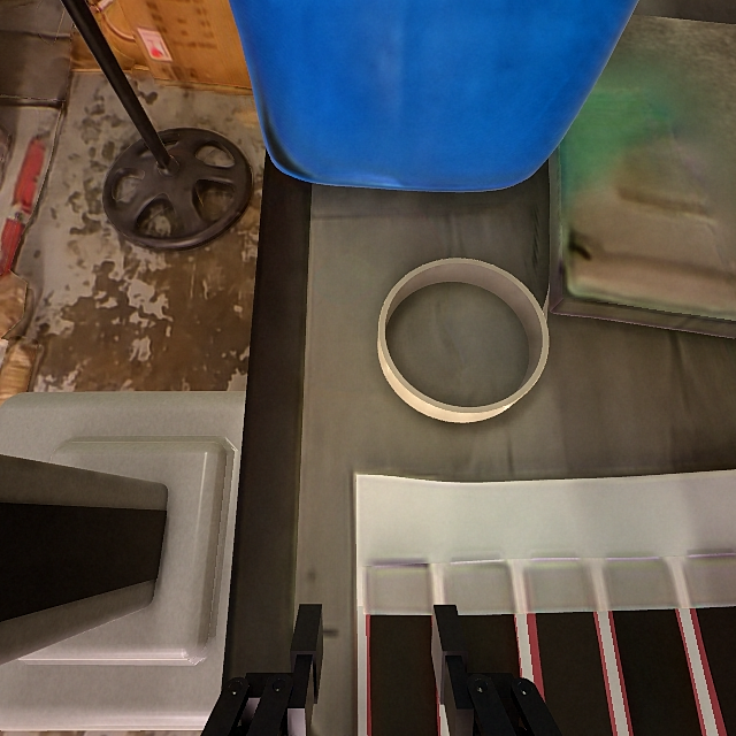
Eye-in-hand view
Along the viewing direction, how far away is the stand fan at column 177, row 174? 120.0 centimeters
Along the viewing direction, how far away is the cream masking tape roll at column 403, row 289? 22.8 centimeters
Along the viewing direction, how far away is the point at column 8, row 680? 60.6 centimeters
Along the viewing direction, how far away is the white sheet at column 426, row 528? 19.8 centimeters
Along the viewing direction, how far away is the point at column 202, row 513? 64.2 centimeters
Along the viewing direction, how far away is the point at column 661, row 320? 22.5 centimeters
